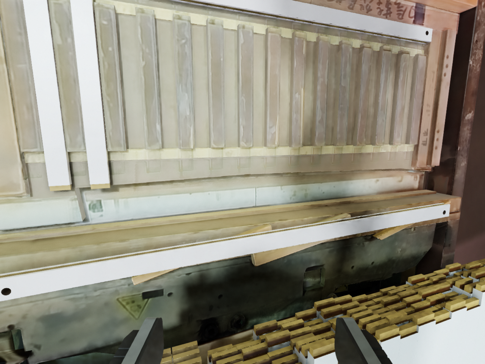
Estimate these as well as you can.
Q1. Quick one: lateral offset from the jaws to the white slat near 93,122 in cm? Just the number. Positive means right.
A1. -19.2

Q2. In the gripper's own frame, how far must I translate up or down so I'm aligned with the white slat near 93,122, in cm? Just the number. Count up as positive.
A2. 11.4

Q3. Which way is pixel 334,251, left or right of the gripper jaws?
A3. right

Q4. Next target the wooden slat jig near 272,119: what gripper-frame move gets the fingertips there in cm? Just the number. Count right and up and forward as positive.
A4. [4.4, 12.3, 30.3]

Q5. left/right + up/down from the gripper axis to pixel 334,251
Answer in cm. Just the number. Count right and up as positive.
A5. [16.6, -11.3]

